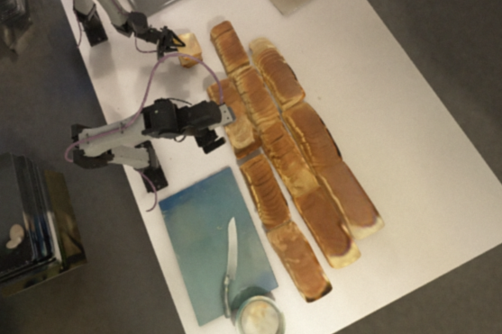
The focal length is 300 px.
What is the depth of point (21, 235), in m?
1.50
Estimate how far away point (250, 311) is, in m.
1.00
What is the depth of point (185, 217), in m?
1.13
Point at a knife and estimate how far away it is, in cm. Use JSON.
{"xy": [231, 230], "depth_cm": 109.9}
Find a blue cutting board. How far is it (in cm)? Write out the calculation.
Position in the image: (208, 198)
Edge pixels: (177, 261), (256, 229)
Size in pixels = √((256 - 177)² + (261 - 229)²) = 85 px
True size ≈ 30.5 cm
Distance from the camera = focal length × true size / size in pixels = 300 × 30.5 / 85 = 107.6 cm
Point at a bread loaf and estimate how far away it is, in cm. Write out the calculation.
Position in the image: (305, 266)
Edge pixels: (285, 269), (314, 252)
Size in pixels = √((314 - 285)² + (269 - 252)²) = 34 px
True size ≈ 11.2 cm
Distance from the camera = focal length × true size / size in pixels = 300 × 11.2 / 34 = 98.8 cm
